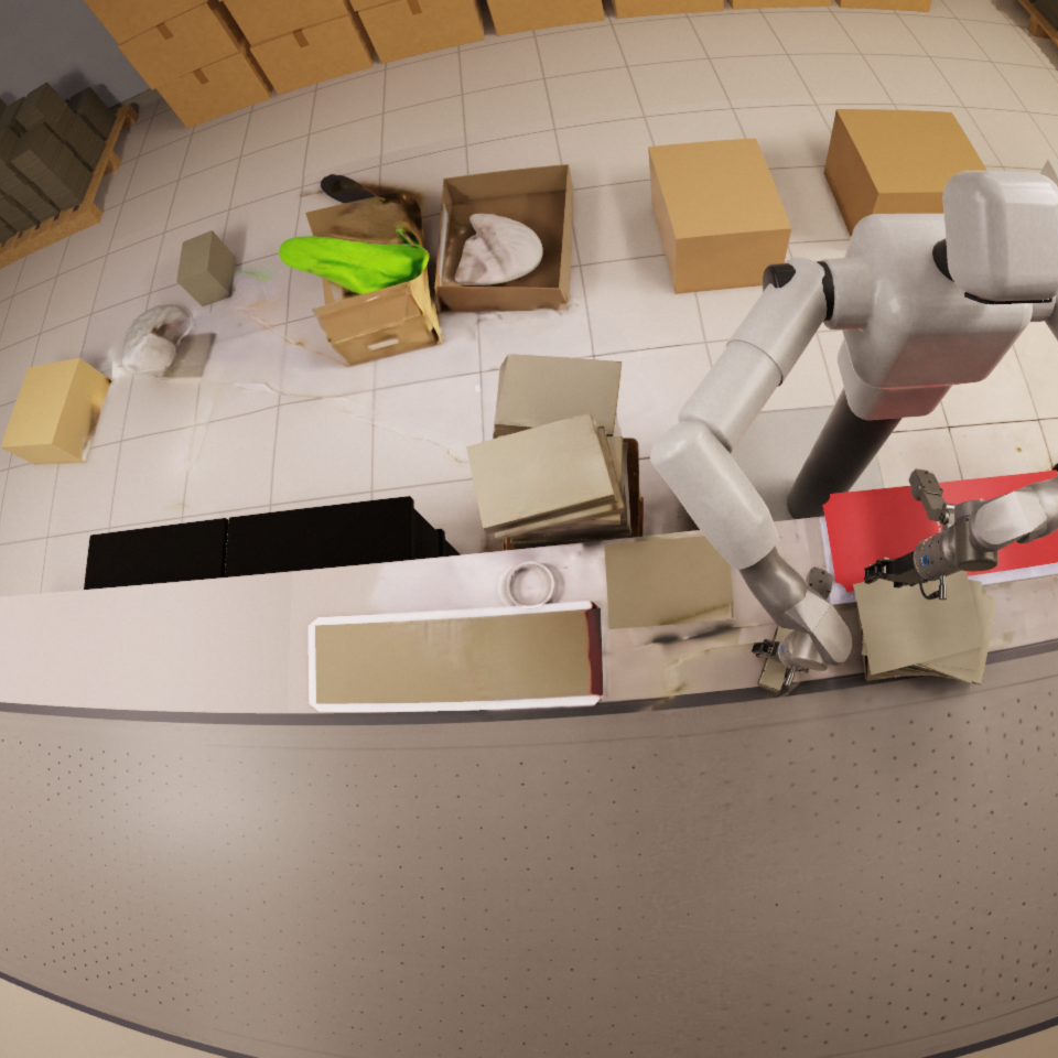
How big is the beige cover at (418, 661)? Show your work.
Physical size ≈ 57.1 cm
Edge pixels: (308, 667), (601, 652)
Apparent size = √((601 − 308)² + (667 − 652)²) = 293 px
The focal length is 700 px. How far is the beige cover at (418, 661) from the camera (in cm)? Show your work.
Depth = focal length × physical size ÷ apparent size = 700 × 57.1 ÷ 293 = 136.4 cm
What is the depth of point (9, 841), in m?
1.455
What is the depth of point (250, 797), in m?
1.313
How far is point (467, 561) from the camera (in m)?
1.332
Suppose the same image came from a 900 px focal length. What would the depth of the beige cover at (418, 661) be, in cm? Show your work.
Depth = focal length × physical size ÷ apparent size = 900 × 57.1 ÷ 293 = 175.4 cm
